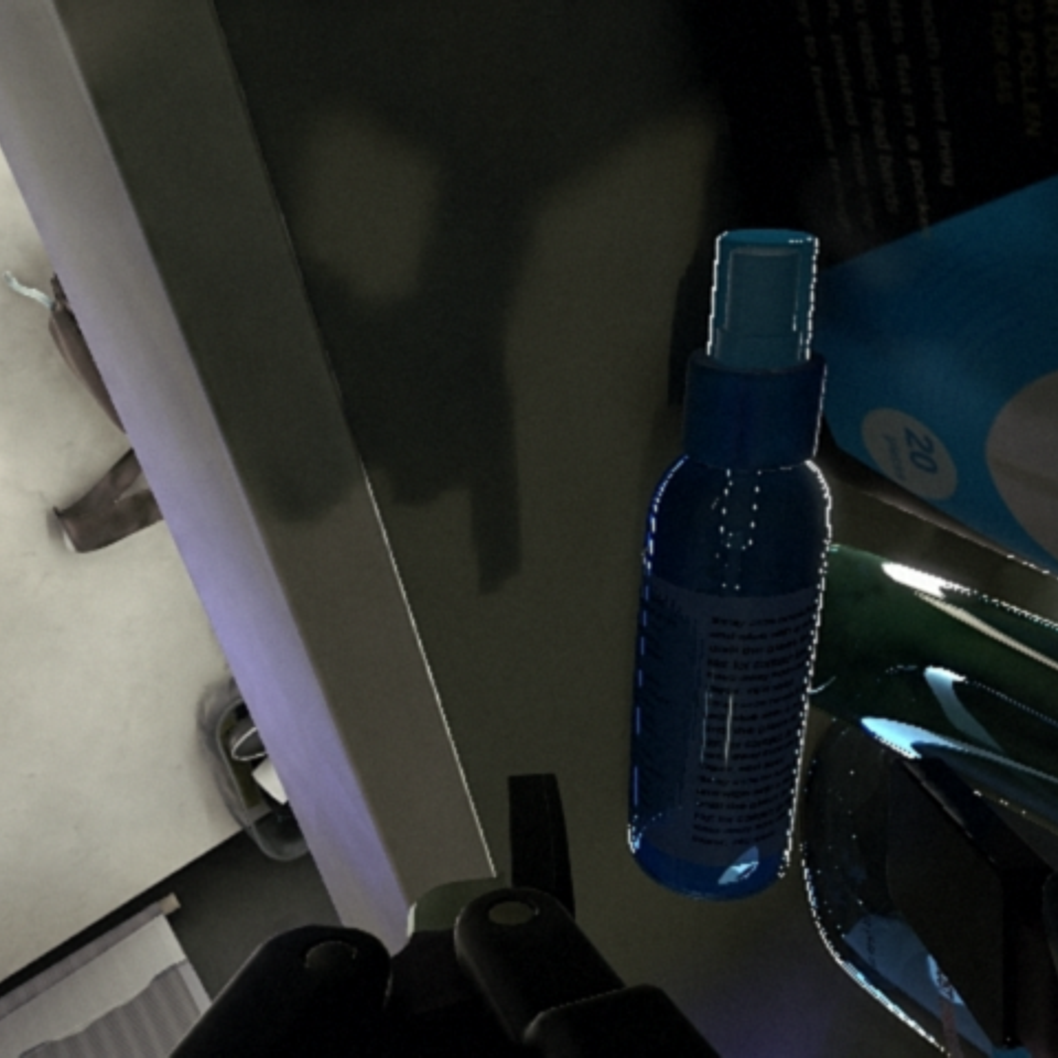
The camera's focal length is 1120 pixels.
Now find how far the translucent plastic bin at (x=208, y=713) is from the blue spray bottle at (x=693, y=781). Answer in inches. 24.2 in
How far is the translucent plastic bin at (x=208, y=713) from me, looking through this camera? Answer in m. 0.769 m
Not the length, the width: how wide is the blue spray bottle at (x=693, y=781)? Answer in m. 0.032 m
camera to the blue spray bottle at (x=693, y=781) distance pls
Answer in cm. 20.6 cm
